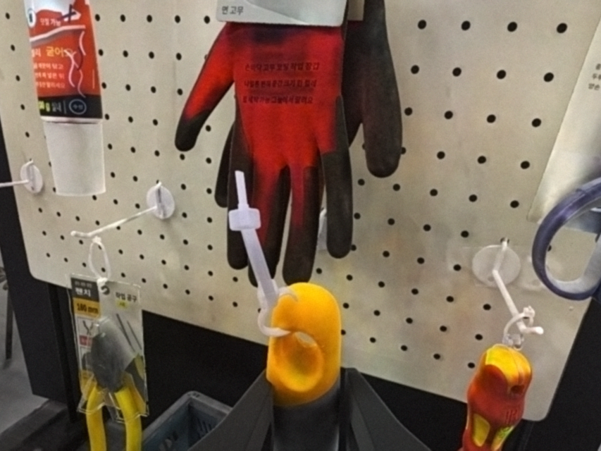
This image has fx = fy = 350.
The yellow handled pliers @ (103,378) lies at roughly 31.7 centimetres from the camera.
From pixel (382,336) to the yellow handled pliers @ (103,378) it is 25.0 centimetres.
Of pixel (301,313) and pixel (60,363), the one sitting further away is pixel (60,363).
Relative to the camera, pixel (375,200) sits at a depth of 28.4 centimetres.
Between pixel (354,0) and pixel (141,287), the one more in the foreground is pixel (354,0).
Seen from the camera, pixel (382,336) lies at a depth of 31.6 centimetres.
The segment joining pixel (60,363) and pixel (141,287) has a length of 25.0 centimetres.
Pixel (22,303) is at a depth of 55.7 centimetres.
